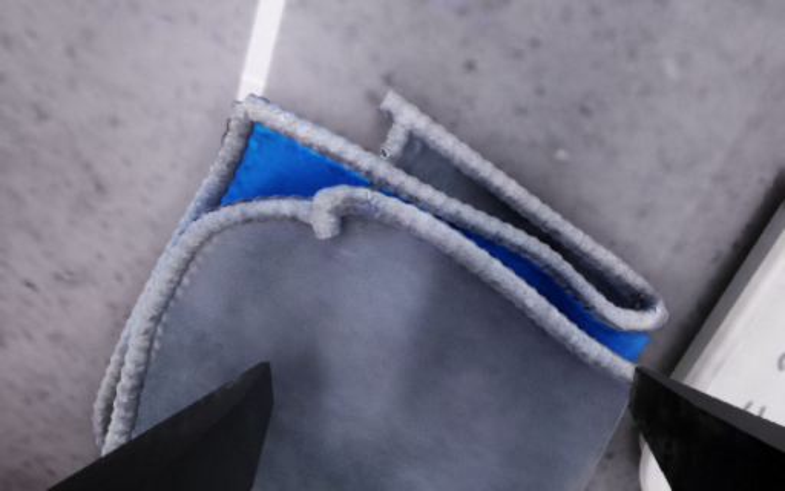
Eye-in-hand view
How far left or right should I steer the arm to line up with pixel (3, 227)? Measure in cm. left 11.4
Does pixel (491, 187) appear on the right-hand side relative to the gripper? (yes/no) Yes
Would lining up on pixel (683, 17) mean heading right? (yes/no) Yes
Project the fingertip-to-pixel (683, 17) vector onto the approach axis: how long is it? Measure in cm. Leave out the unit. 4.7
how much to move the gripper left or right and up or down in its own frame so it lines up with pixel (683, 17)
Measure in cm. right 6.4, then up 7.9
